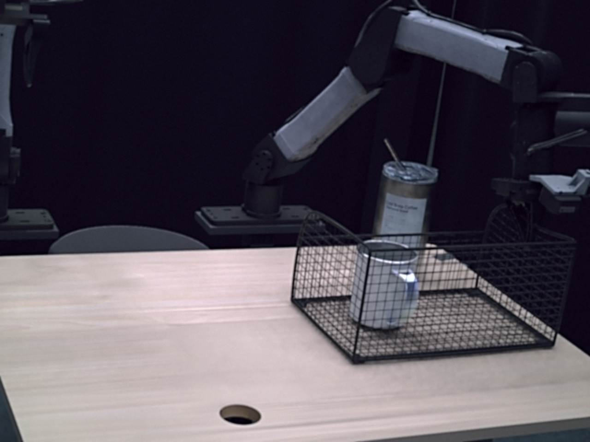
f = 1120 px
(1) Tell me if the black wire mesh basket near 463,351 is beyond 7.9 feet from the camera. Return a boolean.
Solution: false
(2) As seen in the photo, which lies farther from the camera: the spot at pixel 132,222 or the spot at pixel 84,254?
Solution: the spot at pixel 132,222
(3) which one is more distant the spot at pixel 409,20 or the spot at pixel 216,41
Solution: the spot at pixel 216,41
